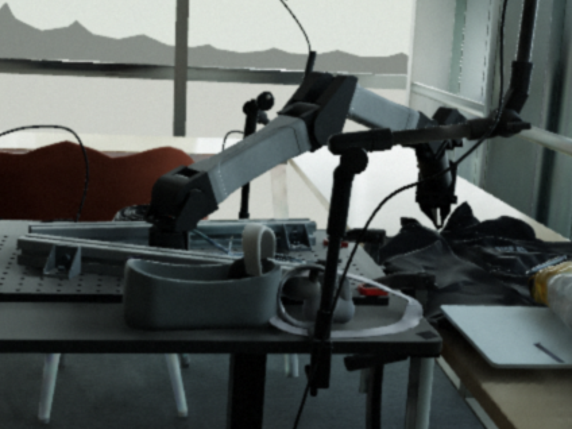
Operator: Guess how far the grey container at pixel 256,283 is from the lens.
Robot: 1.12m
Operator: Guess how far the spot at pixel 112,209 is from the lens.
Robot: 2.48m
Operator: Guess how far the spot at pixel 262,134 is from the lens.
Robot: 1.43m
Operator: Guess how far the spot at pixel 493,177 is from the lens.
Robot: 2.68m
